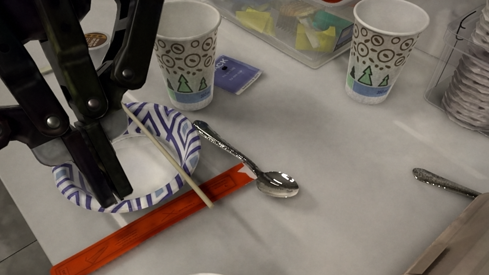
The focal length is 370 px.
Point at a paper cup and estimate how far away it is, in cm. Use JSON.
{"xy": [181, 38], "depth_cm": 39.3}
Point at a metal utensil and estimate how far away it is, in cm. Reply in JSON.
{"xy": [441, 183], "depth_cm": 40.9}
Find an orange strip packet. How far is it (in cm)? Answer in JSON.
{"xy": [99, 254], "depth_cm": 34.4}
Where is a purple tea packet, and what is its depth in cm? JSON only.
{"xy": [232, 79], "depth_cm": 52.9}
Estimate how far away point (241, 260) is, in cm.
34.8
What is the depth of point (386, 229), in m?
0.373
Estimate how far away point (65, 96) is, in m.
0.163
